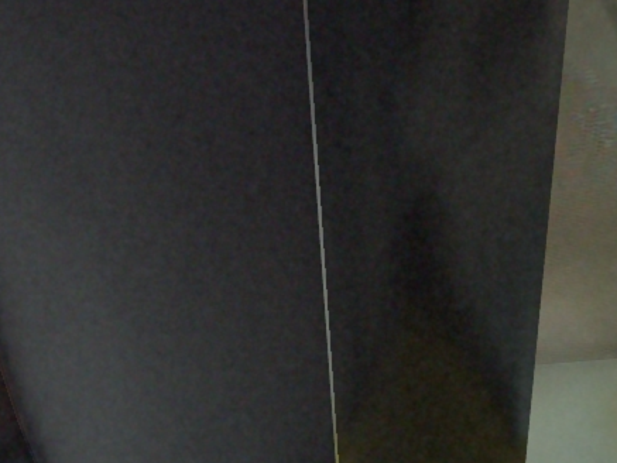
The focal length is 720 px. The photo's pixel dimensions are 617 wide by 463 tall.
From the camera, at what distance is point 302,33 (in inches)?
2.96

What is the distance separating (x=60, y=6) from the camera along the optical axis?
0.128 meters

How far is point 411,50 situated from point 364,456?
2.9 centimetres

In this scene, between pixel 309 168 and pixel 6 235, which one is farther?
pixel 6 235

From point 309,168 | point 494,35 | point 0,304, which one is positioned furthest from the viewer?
point 0,304

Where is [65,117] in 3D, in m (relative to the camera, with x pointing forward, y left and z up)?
(0.145, 0.047, 0.022)

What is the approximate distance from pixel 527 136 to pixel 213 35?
5.7 cm

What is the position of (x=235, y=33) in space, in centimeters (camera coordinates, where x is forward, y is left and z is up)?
(8.6, 0.8, 2.3)

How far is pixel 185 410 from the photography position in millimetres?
145

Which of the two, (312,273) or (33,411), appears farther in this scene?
(33,411)

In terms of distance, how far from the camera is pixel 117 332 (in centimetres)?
16.6

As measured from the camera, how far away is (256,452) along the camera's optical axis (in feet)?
0.402

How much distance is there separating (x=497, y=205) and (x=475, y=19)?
0.44 inches

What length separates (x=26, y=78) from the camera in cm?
15.7

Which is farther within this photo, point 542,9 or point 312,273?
point 312,273

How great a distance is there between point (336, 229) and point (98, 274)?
0.128 metres

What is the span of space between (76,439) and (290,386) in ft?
0.555

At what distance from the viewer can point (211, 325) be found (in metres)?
0.120

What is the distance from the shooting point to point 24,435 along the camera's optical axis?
34.5cm

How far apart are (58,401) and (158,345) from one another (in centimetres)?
12.4

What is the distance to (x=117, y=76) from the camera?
0.387 feet

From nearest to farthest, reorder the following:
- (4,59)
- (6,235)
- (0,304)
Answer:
(4,59), (6,235), (0,304)

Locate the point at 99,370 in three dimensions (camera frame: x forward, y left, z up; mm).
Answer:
(191, 54, -36)
